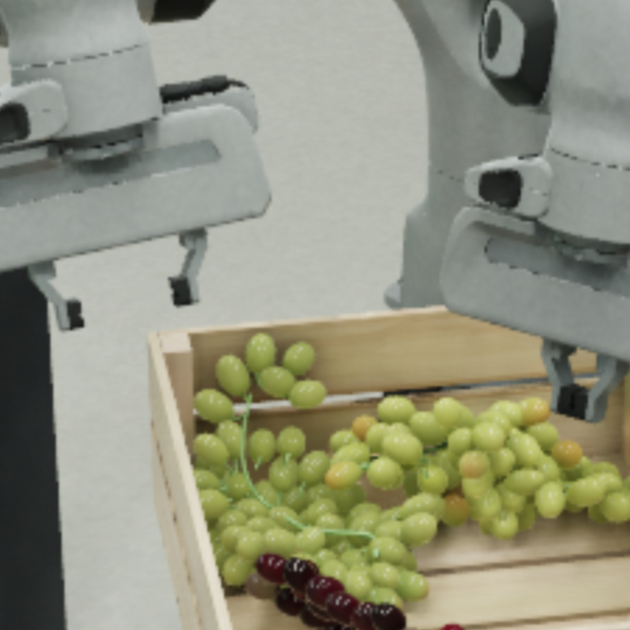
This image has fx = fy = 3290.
Which one is more distant from the lens: the surface at (74, 267) or the surface at (396, 555)? -> The surface at (74, 267) sits farther back.
What depth would a depth sensor at the camera report for the surface at (46, 421)? Measure in m. -> The depth is 2.87 metres.
Quick one: depth of the surface at (63, 194)? Measure in m. -> It's roughly 2.04 metres from the lens.
How far from the surface at (63, 194) is the surface at (46, 421)? Measure in m. -> Around 0.85 metres.
